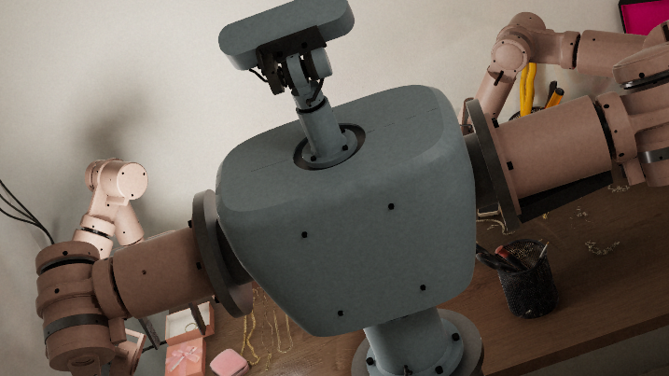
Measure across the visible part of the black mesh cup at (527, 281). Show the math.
Real size ≈ 12.7 cm
Edges: (516, 240), (537, 318)
Size in pixels = √((537 - 516)² + (318 - 240)²) = 81 px
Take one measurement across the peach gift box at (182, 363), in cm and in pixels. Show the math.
Real size ≈ 7.3 cm
Edges: (165, 368), (205, 357)
Size in pixels = √((205 - 165)² + (368 - 357)²) = 41 px
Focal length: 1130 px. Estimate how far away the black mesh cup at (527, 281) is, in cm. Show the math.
Depth = focal length · real size / size in pixels = 1130 · 12.7 / 81 = 177.2 cm
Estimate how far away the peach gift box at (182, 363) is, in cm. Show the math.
Depth = focal length · real size / size in pixels = 1130 · 7.3 / 41 = 201.2 cm
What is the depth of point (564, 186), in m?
1.362
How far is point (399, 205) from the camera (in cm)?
128.5
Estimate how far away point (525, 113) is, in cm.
201.3
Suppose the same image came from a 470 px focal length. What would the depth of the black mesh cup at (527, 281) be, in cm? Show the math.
Depth = focal length · real size / size in pixels = 470 · 12.7 / 81 = 73.7 cm
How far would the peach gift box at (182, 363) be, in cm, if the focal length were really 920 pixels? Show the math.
Depth = focal length · real size / size in pixels = 920 · 7.3 / 41 = 163.8 cm
